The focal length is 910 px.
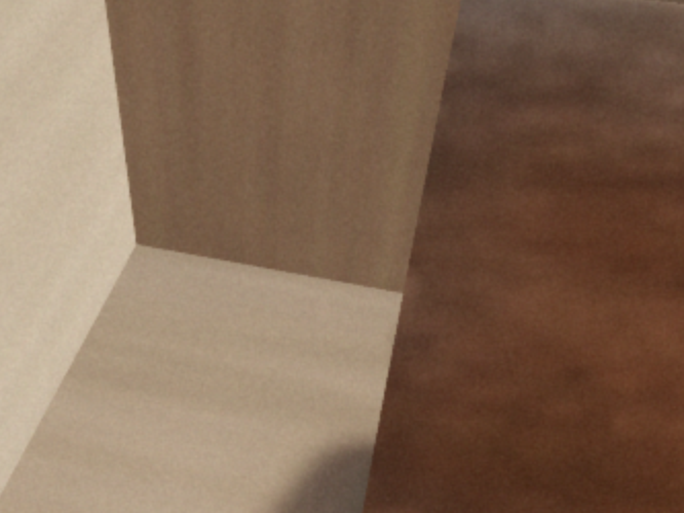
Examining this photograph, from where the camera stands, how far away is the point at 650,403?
115mm

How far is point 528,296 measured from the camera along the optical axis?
0.12 m

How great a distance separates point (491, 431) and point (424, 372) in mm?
12

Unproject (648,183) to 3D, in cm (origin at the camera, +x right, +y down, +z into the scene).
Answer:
(3.8, -0.9, 11.8)

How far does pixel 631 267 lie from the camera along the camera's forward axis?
115mm

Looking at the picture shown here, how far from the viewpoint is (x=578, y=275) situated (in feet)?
0.38

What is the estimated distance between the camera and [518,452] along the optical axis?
119 mm

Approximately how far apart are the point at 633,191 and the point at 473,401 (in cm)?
3.3

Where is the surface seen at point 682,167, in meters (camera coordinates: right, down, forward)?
(0.042, -0.011, 0.119)

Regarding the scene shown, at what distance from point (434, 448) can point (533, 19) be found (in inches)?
2.45

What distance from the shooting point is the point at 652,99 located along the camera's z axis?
124 millimetres

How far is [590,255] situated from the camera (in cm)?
11.6

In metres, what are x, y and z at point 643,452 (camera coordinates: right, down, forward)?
(0.038, 0.025, 0.117)

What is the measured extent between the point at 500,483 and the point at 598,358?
22 millimetres

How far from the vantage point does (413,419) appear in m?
0.12

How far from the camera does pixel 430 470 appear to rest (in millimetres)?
123
